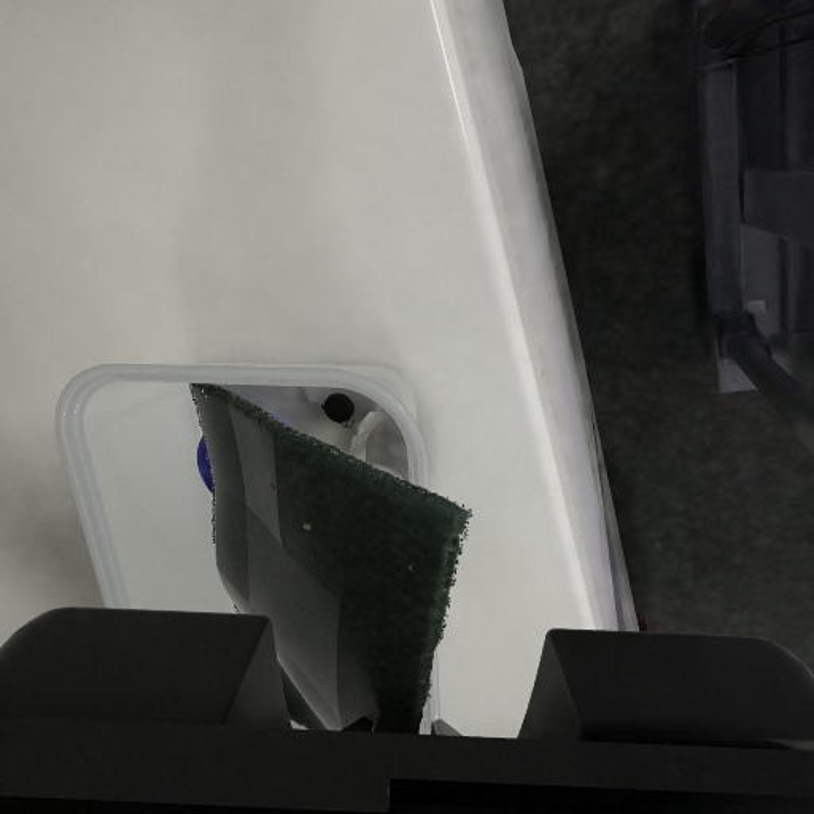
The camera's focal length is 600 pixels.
Alignment to the black stopper at <337, 409>, two components please: lateral and vertical. Measure in inches. Use signs: + is right and down. Answer: [-0.9, -2.0]
How far is the black stopper at <337, 409> in front of your fingers, counting only the direction they point in inches? Answer: 3.3
